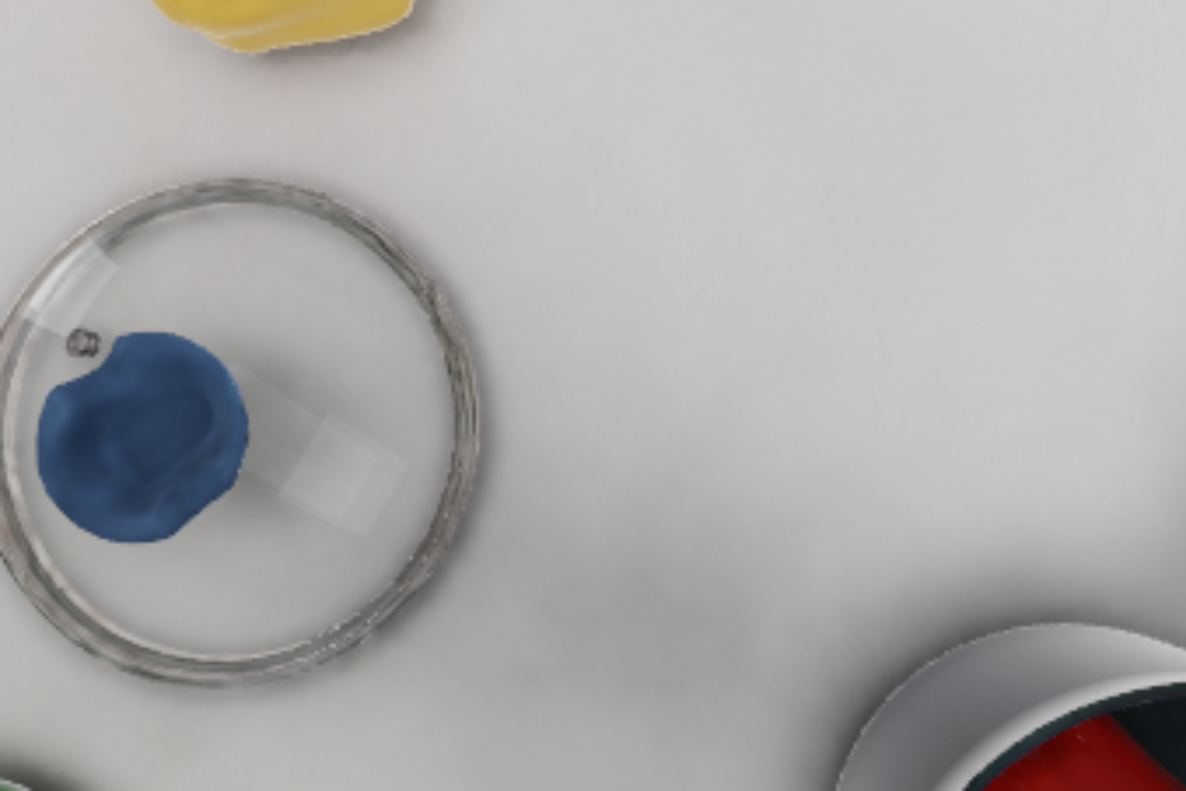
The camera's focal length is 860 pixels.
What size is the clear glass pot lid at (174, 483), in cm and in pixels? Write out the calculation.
Actual span ~ 17.0 cm
Endpoints: (43, 615), (408, 250)
Span in pixels = sqrt((408 - 43)**2 + (615 - 250)**2) = 516 px
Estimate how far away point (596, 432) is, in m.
0.30
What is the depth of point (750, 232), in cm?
30.2
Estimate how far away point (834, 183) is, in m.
0.30
